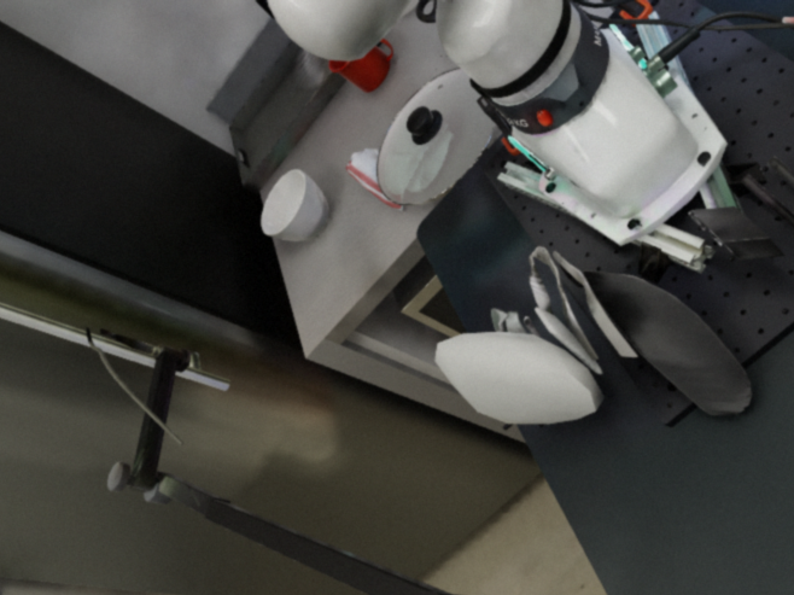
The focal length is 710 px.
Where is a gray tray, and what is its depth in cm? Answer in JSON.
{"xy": [292, 77], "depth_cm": 159.3}
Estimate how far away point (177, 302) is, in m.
1.172
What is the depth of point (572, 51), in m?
0.641
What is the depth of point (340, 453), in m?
1.482
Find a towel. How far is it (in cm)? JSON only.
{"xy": [367, 158], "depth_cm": 118.3}
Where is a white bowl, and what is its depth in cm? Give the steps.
Location: (304, 206)
Opposite edges: (282, 238), (311, 179)
Apparent size = sqrt((311 - 282)^2 + (238 - 179)^2) = 66 px
Physical size ≈ 11.6 cm
Depth = focal length * physical size / apparent size = 710 * 11.6 / 66 = 124.8 cm
